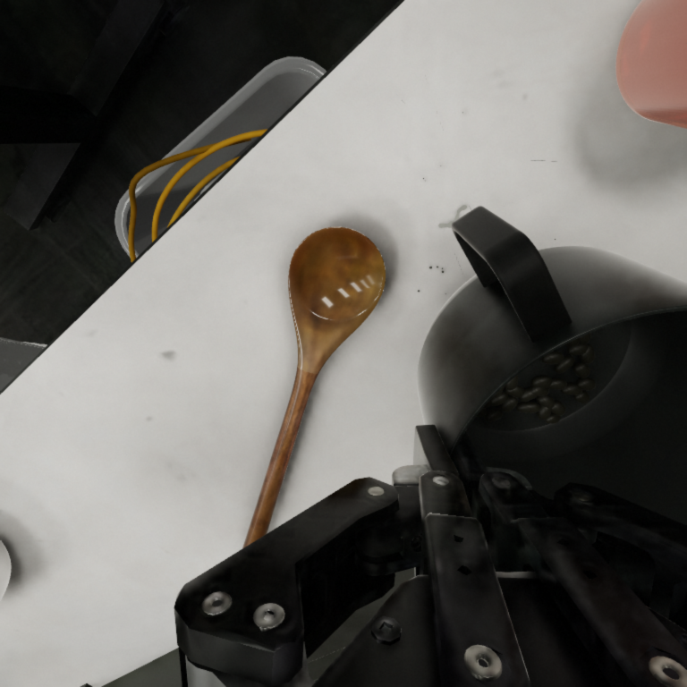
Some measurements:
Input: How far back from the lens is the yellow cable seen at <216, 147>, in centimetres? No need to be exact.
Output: Roughly 41 cm.
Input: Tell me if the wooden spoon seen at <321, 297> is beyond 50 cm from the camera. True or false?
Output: False.
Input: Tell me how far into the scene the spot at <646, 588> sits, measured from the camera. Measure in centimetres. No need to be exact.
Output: 11 cm, roughly.
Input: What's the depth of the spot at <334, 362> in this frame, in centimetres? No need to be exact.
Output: I'd estimate 26 cm.
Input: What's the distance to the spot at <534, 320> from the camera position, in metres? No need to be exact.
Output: Roughly 0.13 m.
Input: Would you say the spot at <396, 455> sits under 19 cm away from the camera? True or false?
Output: False.
